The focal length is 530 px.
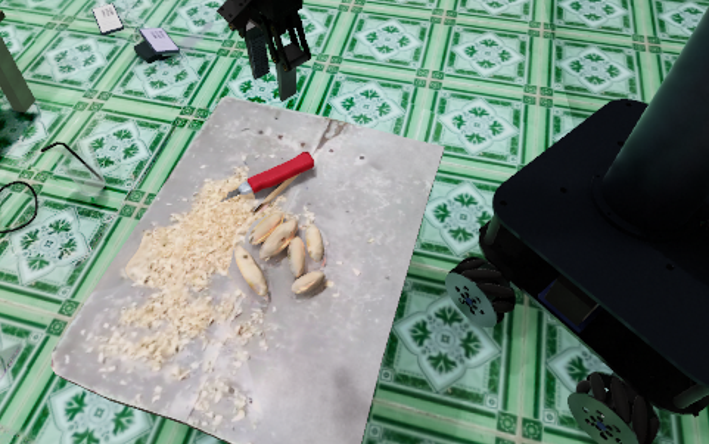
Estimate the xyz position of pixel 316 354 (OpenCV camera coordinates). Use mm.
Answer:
(-61, 205, 828)

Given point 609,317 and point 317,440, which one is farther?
point 609,317

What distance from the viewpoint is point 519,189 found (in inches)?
40.75

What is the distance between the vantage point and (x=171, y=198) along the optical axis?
0.99 metres

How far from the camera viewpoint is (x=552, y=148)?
1095 mm

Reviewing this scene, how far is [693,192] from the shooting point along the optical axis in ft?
2.87

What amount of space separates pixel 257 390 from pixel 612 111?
0.93 metres

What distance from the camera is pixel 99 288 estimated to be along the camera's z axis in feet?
2.91

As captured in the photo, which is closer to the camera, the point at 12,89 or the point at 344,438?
the point at 344,438

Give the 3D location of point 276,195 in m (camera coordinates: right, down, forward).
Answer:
(-0.149, -0.051, 0.994)

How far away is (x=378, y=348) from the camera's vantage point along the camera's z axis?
835 millimetres

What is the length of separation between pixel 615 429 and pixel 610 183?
1.408 ft

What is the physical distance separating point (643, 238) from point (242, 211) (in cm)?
72.2

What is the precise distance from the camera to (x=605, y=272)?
3.070 feet

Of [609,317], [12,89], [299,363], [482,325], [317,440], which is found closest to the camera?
[317,440]

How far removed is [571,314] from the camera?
3.290 ft

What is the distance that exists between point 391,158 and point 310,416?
51.1 centimetres
